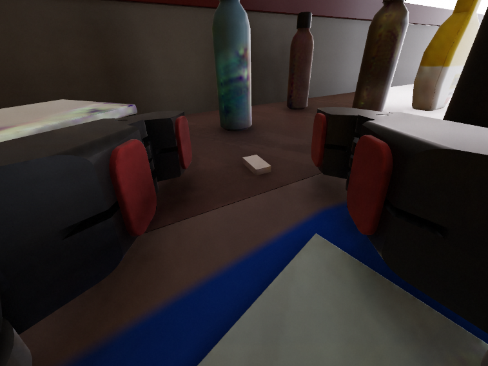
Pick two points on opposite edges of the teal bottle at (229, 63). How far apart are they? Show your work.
True span ≈ 4.5 cm
Opposite edges: (214, 65), (250, 62)
Apparent span = √((250 - 214)² + (65 - 62)²) = 36 px
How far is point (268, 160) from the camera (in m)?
0.21
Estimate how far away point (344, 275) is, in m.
0.09
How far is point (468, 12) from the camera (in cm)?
31.2
